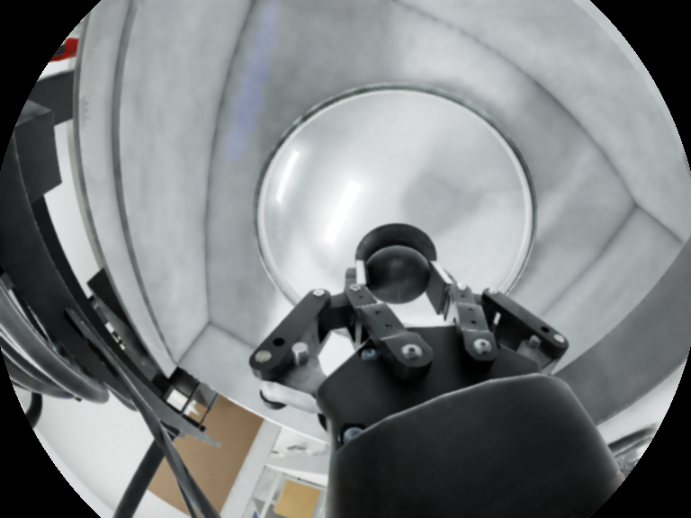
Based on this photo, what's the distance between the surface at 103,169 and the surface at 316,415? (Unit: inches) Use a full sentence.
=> The surface at 316,415 lies at a distance from the surface at 103,169 of about 19.4 inches.
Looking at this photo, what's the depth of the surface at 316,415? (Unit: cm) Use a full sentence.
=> The distance between the lens and the surface at 316,415 is 40.6 centimetres.
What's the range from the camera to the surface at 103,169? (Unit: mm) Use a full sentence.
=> The estimated depth of the surface at 103,169 from the camera is 119 millimetres.
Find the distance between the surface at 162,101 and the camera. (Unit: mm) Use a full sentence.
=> The surface at 162,101 lies at roughly 130 millimetres from the camera.
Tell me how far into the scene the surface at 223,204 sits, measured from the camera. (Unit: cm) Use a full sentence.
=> The estimated depth of the surface at 223,204 from the camera is 27.2 centimetres.
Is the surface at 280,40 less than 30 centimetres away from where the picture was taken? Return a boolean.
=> True
